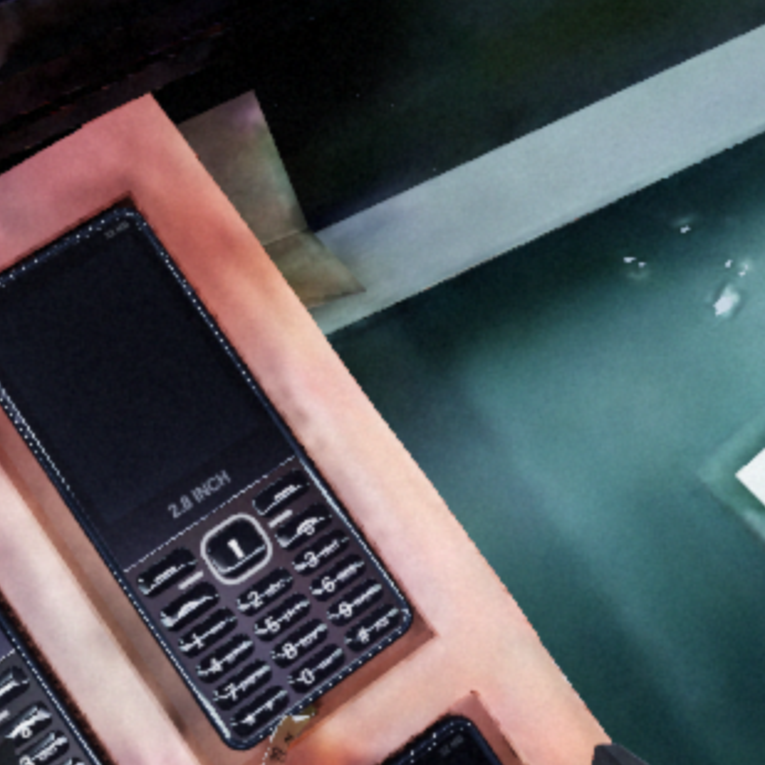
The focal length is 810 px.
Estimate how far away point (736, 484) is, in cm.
31.5
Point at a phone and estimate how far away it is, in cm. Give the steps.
Pixel: (127, 407)
Endpoints: (37, 255), (329, 692)
Span in pixels = √((329 − 37)² + (692 − 255)²) = 526 px
Real span ≈ 12.7 cm
Distance = focal length × real span / span in pixels = 810 × 12.7 / 526 = 19.6 cm
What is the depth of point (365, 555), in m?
0.197
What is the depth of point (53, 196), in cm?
20.2
